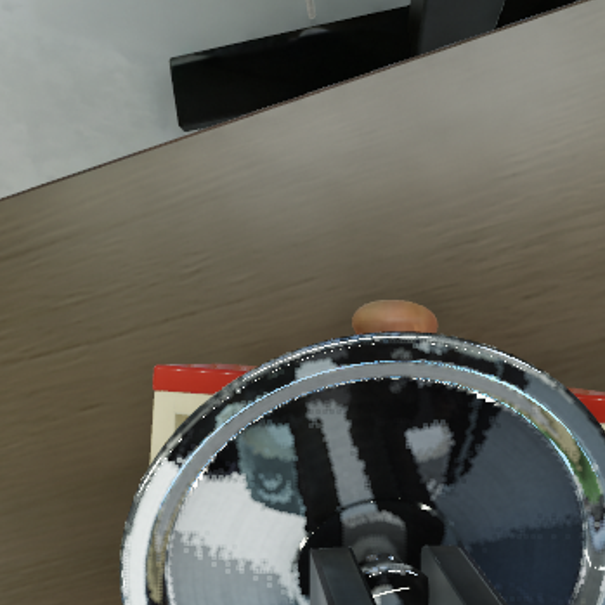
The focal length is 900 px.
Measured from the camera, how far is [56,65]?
3.488ft

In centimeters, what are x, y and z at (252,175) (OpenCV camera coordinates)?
(-1.8, -4.3, 31.2)

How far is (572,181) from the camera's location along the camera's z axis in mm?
303

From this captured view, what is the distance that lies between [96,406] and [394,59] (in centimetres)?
76.7

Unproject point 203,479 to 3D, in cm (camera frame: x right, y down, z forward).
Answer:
(-1.8, 3.2, 16.2)

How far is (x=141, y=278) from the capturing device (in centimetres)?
31.3

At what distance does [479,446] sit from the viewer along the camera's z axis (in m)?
0.17

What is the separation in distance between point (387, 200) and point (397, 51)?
0.73 metres

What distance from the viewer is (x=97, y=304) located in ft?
1.03

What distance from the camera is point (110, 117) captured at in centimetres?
105.3

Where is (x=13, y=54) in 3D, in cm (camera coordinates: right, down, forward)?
(-34.5, -29.4, 106.9)

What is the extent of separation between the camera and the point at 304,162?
1.019 feet

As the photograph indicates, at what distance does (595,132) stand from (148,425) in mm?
176

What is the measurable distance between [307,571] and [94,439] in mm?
160

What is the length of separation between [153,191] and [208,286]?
39 millimetres

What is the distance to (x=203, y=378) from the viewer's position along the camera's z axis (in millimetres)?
211

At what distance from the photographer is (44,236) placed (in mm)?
317
